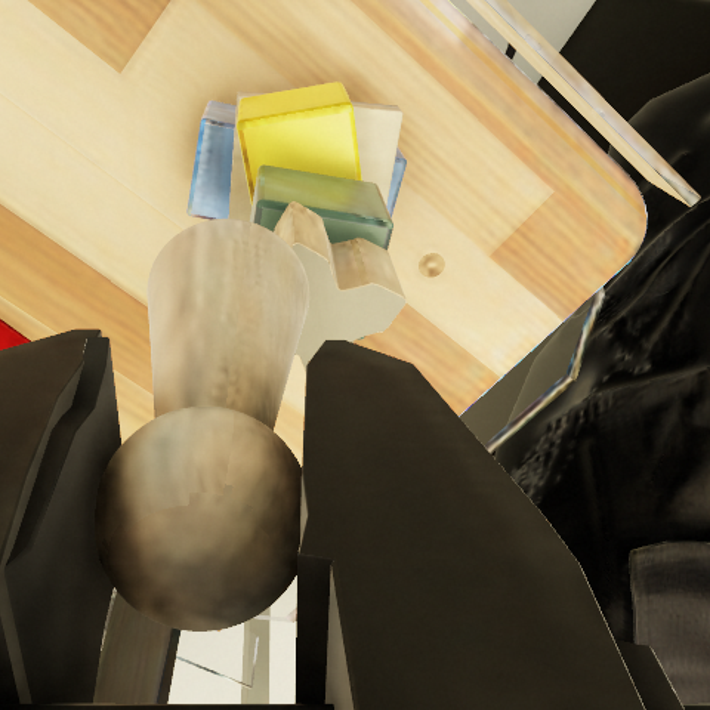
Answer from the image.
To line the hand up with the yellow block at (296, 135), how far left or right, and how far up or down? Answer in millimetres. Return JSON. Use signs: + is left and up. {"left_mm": -11, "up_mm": 5}
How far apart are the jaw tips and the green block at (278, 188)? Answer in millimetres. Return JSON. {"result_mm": 99}
